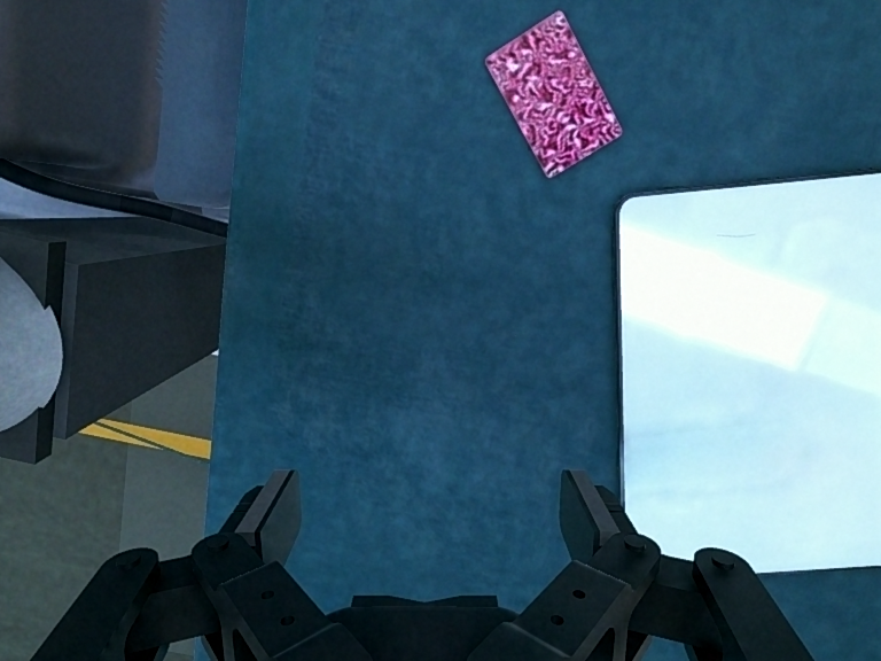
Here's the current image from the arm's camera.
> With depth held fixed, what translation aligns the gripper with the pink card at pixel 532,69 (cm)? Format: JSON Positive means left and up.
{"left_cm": -6.3, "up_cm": 18.1}
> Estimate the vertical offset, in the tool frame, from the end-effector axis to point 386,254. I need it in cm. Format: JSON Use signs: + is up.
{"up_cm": 6.2}
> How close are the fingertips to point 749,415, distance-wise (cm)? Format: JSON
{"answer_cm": 31.1}
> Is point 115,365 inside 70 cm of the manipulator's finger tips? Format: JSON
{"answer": true}
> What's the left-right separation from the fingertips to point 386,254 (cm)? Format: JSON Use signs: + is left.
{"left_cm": 3.5}
